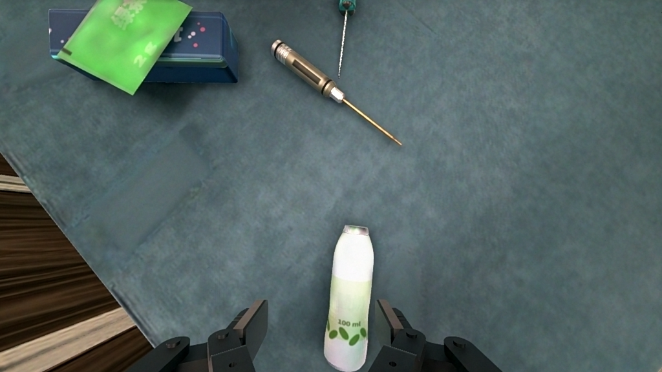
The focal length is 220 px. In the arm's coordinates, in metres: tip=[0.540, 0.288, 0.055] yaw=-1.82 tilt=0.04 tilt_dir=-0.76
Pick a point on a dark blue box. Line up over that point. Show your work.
Dark blue box: pixel (205, 76)
Where the gripper would land: (323, 279)
Gap right in the image ≈ -0.125 m
Gap up in the image ≈ 0.206 m
Image right, in the arm's axes = (cos(yaw), sin(yaw)) = (cos(-1.82), sin(-1.82)) = (-0.247, -0.969)
Image up, in the arm's axes = (-sin(yaw), cos(yaw)) = (0.969, -0.247)
Move = gap right × image right + gap up × image up = -0.125 × (-0.247, -0.969) + 0.206 × (0.969, -0.247) = (0.230, 0.070) m
New position = tip + move = (0.540, 0.288) + (0.230, 0.070) = (0.770, 0.358) m
Distance to move = √(0.230² + 0.070²) = 0.240 m
Lined up before the move (within 0.02 m)? 0.240 ≥ 0.02, so no
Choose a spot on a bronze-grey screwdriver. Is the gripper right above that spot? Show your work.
Bronze-grey screwdriver: pixel (278, 47)
Where the gripper would land: (323, 279)
Gap right in the image ≈ -0.048 m
Gap up in the image ≈ 0.237 m
Image right, in the arm's axes = (cos(yaw), sin(yaw)) = (cos(-1.82), sin(-1.82)) = (-0.247, -0.969)
Image up, in the arm's axes = (-sin(yaw), cos(yaw)) = (0.969, -0.247)
Move = gap right × image right + gap up × image up = -0.048 × (-0.247, -0.969) + 0.237 × (0.969, -0.247) = (0.242, -0.012) m
New position = tip + move = (0.540, 0.288) + (0.242, -0.012) = (0.782, 0.276) m
Distance to move = √(0.242² + (-0.012)²) = 0.242 m
Lined up (within 0.02 m)? 0.242 ≥ 0.02, so no
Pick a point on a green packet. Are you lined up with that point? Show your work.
Green packet: pixel (133, 25)
Where the gripper would land: (323, 279)
Gap right in the image ≈ -0.173 m
Gap up in the image ≈ 0.233 m
Image right, in the arm's axes = (cos(yaw), sin(yaw)) = (cos(-1.82), sin(-1.82)) = (-0.247, -0.969)
Image up, in the arm's axes = (-sin(yaw), cos(yaw)) = (0.969, -0.247)
Move = gap right × image right + gap up × image up = -0.173 × (-0.247, -0.969) + 0.233 × (0.969, -0.247) = (0.269, 0.110) m
New position = tip + move = (0.540, 0.288) + (0.269, 0.110) = (0.809, 0.398) m
Distance to move = √(0.269² + 0.110²) = 0.291 m
Lined up (within 0.02 m)? 0.291 ≥ 0.02, so no
